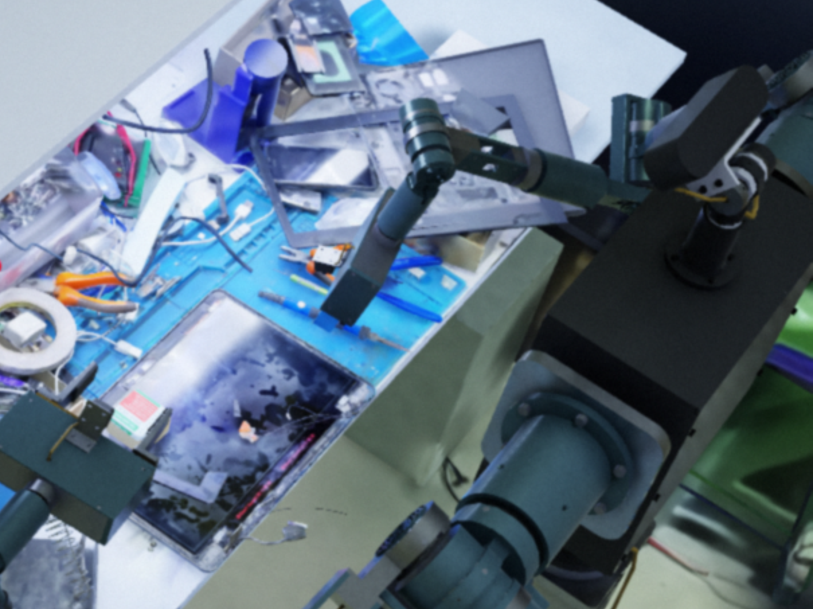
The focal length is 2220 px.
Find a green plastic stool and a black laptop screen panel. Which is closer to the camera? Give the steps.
Green plastic stool: pixel (801, 557), depth ~ 341.5 cm
Black laptop screen panel: pixel (312, 387), depth ~ 259.9 cm
Depths: 259.9 < 341.5
Closer to the camera: black laptop screen panel
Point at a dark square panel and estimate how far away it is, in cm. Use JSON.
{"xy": [323, 65], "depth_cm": 284.9}
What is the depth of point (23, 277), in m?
2.58
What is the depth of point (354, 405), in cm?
259.3
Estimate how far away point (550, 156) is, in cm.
255.0
